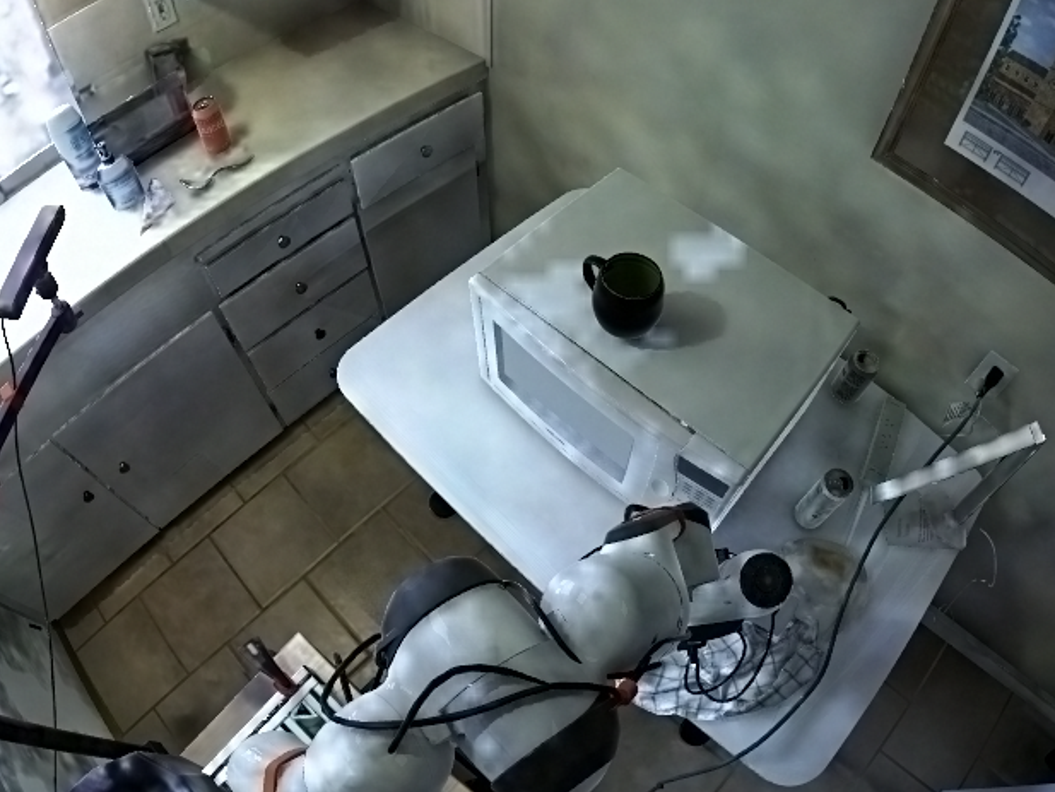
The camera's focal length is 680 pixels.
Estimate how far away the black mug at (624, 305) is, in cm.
98.4
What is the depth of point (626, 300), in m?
0.914
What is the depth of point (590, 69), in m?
1.380
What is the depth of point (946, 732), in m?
1.646
